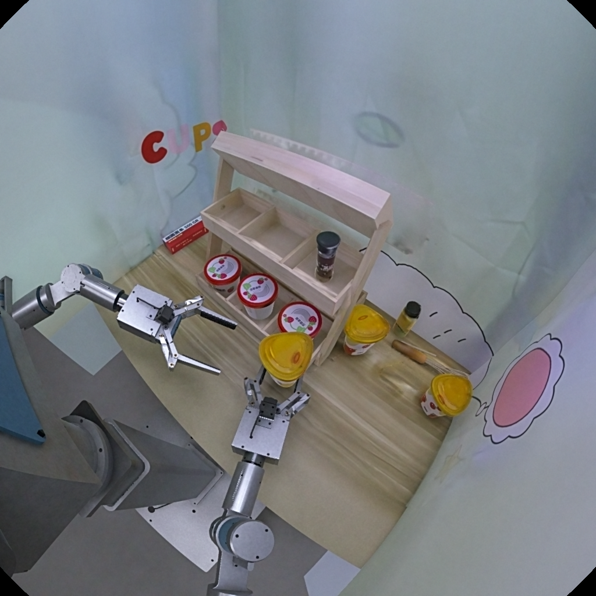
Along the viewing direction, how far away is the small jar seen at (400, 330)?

~689 mm

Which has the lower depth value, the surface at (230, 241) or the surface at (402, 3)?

The surface at (402, 3)

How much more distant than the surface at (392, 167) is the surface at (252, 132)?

~161 mm

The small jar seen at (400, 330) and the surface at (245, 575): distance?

~638 mm

